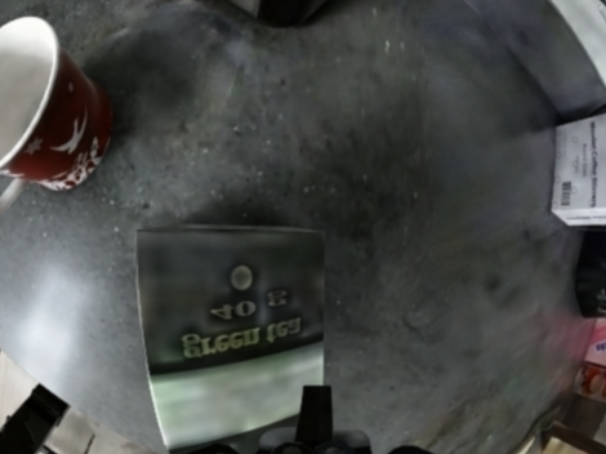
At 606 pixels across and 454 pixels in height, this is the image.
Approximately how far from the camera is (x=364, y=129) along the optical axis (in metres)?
0.236

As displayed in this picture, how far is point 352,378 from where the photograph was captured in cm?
24.0

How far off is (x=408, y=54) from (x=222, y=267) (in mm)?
268

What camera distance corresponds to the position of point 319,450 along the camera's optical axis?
0.067 m

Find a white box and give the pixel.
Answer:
(584,147)

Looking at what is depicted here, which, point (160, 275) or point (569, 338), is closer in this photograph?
point (160, 275)

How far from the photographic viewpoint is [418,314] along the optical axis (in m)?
0.255

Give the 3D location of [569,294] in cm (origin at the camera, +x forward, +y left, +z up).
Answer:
(34.0, -43.4, -12.8)

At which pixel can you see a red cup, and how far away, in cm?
[35,93], 14.9 cm

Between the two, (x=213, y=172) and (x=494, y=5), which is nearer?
(x=213, y=172)

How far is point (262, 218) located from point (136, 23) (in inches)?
8.00

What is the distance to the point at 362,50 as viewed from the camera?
23.4cm

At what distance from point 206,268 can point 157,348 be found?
37 mm

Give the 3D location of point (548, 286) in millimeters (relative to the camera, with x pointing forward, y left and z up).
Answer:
(317, -350, -98)

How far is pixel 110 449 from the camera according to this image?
0.910 metres

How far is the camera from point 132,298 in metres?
0.194

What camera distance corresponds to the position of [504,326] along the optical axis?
29.1cm

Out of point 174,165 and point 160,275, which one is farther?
point 174,165

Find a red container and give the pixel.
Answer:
(593, 388)

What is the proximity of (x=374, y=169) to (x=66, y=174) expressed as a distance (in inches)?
9.51
